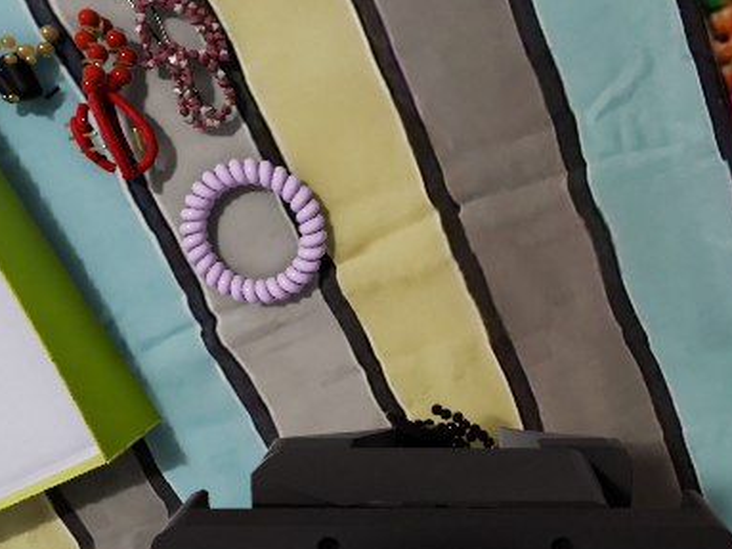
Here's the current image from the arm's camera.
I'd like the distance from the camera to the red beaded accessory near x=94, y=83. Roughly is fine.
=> roughly 23 cm
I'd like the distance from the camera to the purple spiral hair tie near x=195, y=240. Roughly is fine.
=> roughly 24 cm
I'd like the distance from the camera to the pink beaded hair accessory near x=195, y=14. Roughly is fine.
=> roughly 22 cm
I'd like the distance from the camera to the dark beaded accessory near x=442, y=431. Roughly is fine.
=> roughly 19 cm
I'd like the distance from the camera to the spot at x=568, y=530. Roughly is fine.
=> roughly 10 cm
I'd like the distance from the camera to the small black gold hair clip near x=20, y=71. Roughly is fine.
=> roughly 24 cm
